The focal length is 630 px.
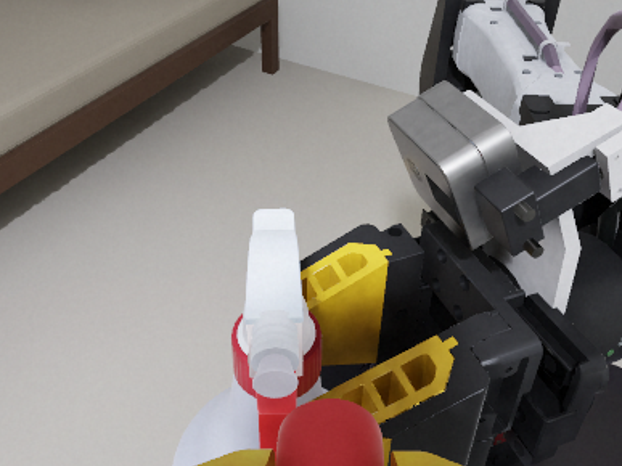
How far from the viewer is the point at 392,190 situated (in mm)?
1925

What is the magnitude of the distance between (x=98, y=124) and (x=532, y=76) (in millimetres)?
1534

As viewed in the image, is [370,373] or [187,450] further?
[187,450]

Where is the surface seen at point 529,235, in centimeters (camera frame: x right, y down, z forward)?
(6.5, 0.1, 18.6)

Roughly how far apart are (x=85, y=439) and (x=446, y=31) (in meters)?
1.130

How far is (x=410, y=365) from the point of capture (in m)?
0.211

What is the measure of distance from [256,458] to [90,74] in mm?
1719

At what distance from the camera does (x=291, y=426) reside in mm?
93

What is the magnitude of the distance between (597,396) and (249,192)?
1.453m

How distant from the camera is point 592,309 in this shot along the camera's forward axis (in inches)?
9.27

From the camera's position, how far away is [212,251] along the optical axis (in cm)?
170.7

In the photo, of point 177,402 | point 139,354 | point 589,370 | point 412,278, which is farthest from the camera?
point 139,354

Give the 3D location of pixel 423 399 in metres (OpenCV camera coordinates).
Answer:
(0.035, 0.052, 0.198)

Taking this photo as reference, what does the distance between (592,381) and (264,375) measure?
119 mm

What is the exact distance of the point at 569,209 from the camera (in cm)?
18.7

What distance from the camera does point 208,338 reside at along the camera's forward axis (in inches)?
58.50

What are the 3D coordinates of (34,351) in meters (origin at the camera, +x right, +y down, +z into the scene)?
(-0.637, 0.272, 1.448)

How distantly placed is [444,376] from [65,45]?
1.745 m

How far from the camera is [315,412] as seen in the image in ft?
0.304

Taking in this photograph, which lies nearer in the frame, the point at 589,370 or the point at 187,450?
the point at 589,370

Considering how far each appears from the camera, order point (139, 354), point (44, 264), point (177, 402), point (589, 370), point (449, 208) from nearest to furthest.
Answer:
1. point (589, 370)
2. point (449, 208)
3. point (177, 402)
4. point (139, 354)
5. point (44, 264)

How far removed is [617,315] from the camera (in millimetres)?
239

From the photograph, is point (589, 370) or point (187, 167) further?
point (187, 167)
